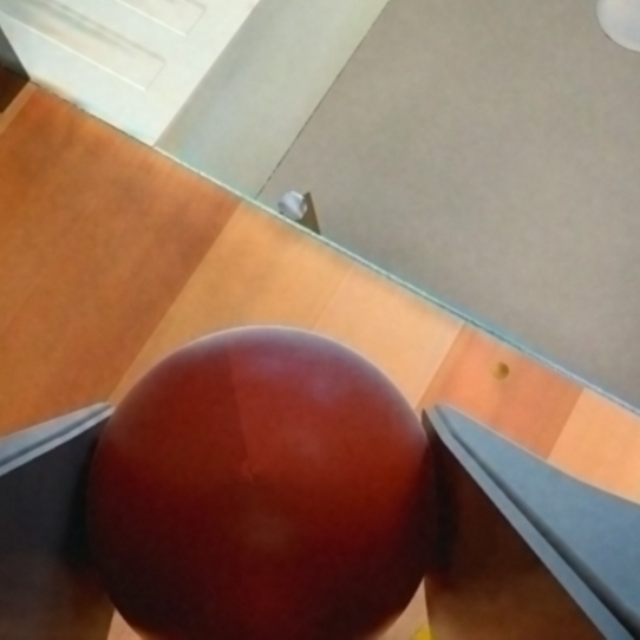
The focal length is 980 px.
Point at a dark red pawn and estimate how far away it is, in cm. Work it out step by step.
Location: (258, 507)
Edges: (87, 482), (435, 482)
Span in pixels = 435 - 87 = 348 px
Actual span: about 2.8 cm
Depth = focal length * actual span / span in pixels = 980 * 2.8 / 348 = 7.9 cm
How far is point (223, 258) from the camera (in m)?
0.23
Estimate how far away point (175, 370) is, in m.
0.08
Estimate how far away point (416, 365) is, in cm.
22.0
